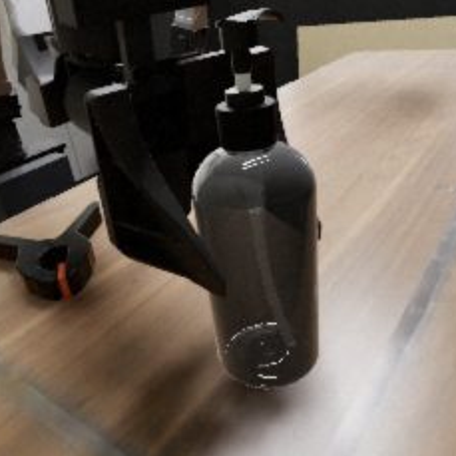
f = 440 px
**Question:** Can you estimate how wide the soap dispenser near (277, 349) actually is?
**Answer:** about 5.7 cm

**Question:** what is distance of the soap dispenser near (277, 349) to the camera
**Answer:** about 26.0 cm

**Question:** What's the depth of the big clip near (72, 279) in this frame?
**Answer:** about 38.9 cm

